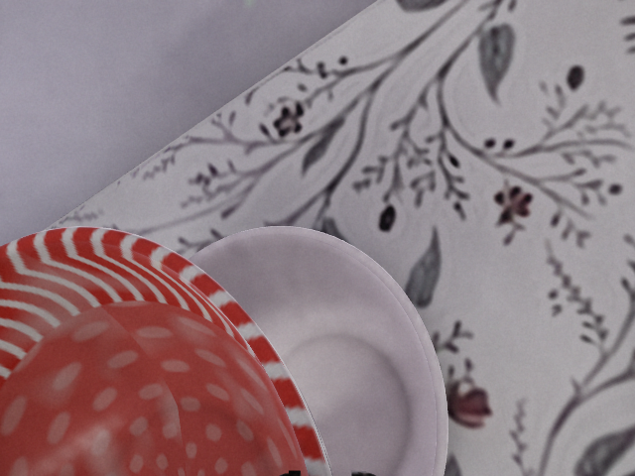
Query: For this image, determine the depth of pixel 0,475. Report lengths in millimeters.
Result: 153
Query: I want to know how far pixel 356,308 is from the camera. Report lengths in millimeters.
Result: 229
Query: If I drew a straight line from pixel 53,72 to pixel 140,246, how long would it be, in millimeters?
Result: 184
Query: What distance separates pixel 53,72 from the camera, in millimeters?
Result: 262
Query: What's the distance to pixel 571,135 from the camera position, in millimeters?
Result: 230
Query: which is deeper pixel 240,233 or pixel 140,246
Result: pixel 240,233
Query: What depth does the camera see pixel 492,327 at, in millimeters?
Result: 226
